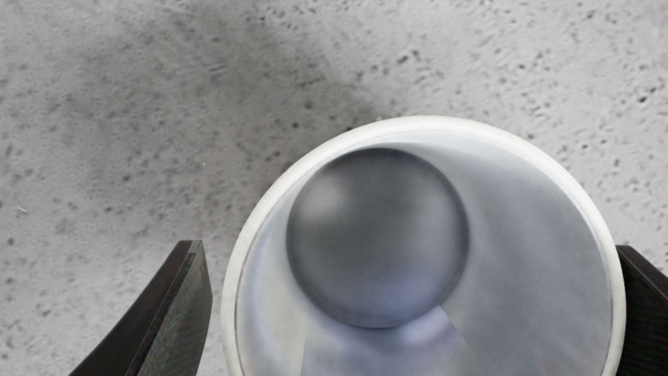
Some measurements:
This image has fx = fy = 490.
Q: From where the camera sits, does the spot at pixel (314, 369) lie nearer than the spot at pixel (244, 151)?
A: Yes.
Q: For my depth test, please say which of the spot at pixel (450, 155) and the spot at pixel (214, 69) is the farther object.
A: spot at pixel (214, 69)
Q: Can you tell how far the spot at pixel (184, 154) is from the camera? Answer in inches. Number only.
A: 7.5
